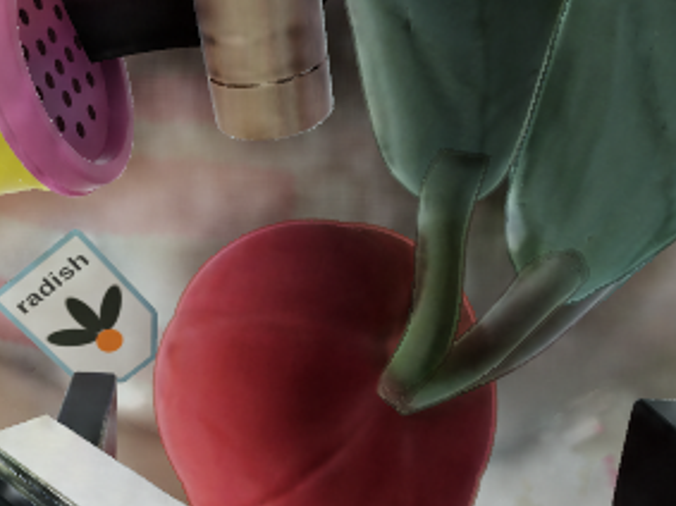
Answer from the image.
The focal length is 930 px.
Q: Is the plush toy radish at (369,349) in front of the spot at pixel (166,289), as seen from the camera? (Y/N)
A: Y
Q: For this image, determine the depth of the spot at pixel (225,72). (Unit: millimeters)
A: 188 millimeters
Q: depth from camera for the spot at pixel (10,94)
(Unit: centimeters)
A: 15.7 centimeters
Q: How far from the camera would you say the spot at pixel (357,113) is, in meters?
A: 0.222 meters
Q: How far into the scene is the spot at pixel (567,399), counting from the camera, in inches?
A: 10.7 inches
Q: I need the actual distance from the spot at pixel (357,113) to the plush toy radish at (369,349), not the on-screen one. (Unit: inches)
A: 2.3 inches
